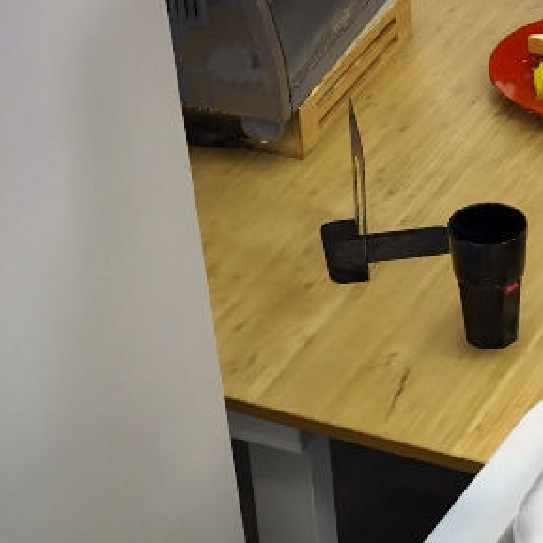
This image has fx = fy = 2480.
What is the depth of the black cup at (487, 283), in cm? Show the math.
Actual size ≈ 14.3 cm
Edge pixels: (487, 203), (487, 349)
Size in the image = 349 - 203 = 146 px
Depth = focal length · actual size / size in the image = 2480 · 14.3 / 146 = 242.9 cm
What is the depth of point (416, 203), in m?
2.648
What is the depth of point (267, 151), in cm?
273.5
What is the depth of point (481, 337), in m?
2.417
